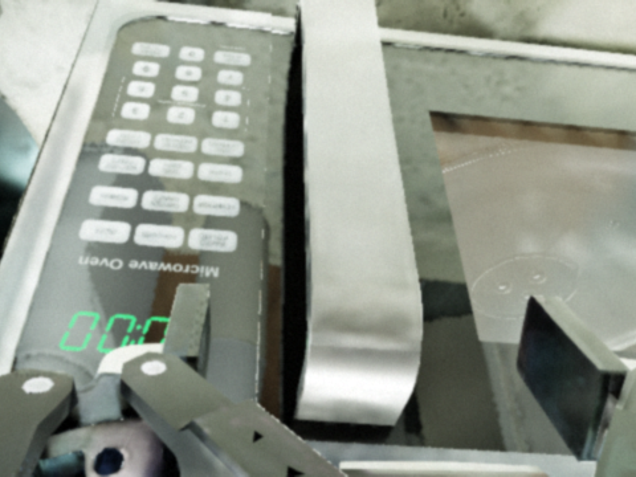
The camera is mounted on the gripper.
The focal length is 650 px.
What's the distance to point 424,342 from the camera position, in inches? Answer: Around 8.4 in.
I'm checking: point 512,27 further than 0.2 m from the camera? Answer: yes
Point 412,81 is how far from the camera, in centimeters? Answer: 31.1 cm from the camera.
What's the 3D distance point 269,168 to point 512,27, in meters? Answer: The distance is about 0.203 m.
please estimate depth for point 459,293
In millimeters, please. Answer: Approximately 230 mm.
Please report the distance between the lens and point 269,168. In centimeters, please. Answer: Point 269,168 sits about 25.7 cm away.
